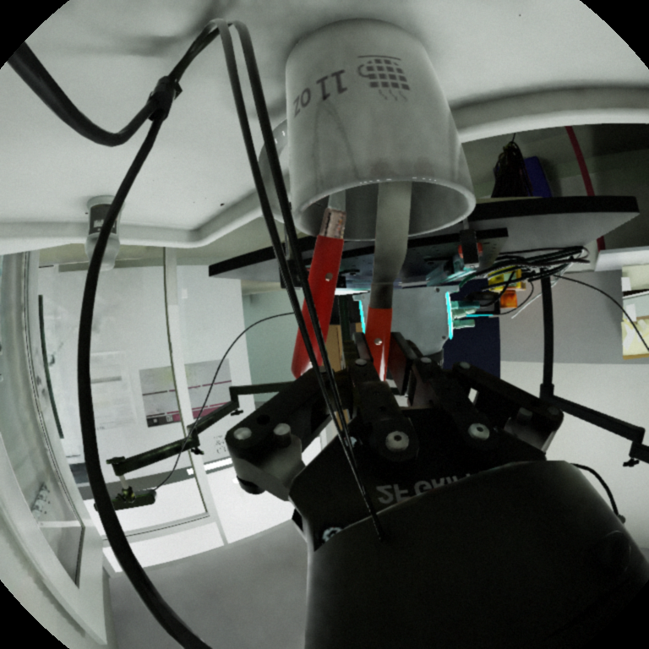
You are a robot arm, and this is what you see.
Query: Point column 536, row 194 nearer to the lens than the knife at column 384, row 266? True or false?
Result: false
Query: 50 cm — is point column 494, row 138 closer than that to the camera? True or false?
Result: false
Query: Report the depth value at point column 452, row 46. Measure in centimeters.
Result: Close to 8.6 cm.
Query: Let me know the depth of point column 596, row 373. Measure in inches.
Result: Close to 46.4 in.
